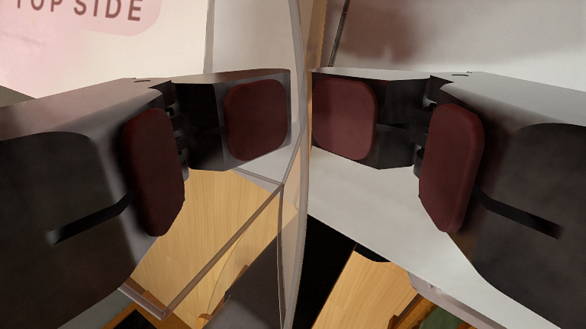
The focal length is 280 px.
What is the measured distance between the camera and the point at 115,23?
0.154 meters

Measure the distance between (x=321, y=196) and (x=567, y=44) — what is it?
0.253 meters

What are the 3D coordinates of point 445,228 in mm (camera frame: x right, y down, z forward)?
(36, 15, 67)

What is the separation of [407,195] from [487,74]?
21.8 cm

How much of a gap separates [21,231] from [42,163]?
11 mm

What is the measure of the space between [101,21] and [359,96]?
15.5 cm

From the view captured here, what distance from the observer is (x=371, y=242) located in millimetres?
343

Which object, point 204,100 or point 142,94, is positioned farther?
point 204,100

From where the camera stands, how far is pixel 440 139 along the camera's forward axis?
7.0 centimetres

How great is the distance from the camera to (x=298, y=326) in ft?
1.373

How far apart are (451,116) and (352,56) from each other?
217 mm

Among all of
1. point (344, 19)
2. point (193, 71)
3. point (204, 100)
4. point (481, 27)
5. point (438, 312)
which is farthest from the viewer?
point (438, 312)

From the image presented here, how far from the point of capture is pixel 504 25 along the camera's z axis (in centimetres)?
19.8

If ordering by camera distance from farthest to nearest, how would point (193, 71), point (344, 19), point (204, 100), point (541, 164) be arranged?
point (344, 19), point (193, 71), point (204, 100), point (541, 164)

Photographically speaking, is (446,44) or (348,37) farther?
(348,37)

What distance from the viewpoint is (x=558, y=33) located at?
0.186 meters

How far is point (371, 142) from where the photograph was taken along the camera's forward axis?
0.102m

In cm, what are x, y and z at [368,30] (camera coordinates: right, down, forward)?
(6.6, -11.7, 24.5)

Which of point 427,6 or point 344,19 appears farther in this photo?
point 344,19

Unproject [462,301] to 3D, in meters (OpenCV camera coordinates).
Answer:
(0.188, 0.153, 0.312)

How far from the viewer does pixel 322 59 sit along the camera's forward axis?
10.91 inches

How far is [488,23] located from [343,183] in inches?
7.67

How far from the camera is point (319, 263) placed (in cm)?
51.4
